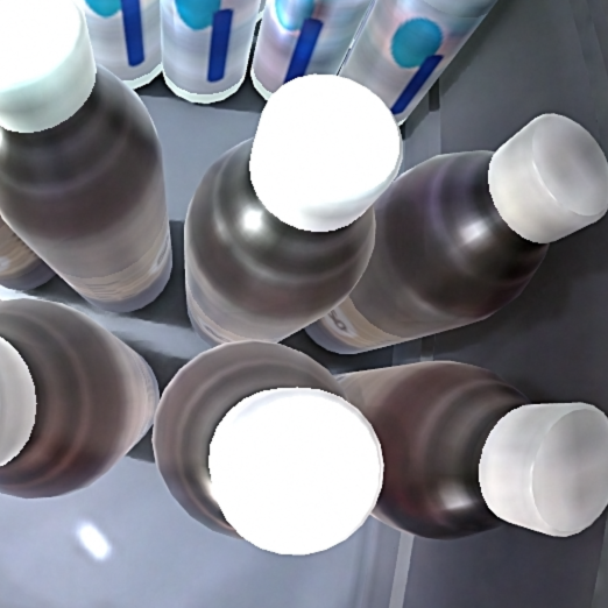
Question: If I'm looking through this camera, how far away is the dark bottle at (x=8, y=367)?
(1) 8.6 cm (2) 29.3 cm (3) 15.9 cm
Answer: 1

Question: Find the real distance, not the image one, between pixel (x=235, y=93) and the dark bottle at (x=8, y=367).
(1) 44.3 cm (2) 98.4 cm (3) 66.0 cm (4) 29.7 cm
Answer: 4

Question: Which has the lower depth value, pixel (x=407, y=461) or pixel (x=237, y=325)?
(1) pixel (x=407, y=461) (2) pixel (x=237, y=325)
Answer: 1

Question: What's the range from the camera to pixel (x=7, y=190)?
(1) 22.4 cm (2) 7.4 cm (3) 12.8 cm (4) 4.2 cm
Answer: 3

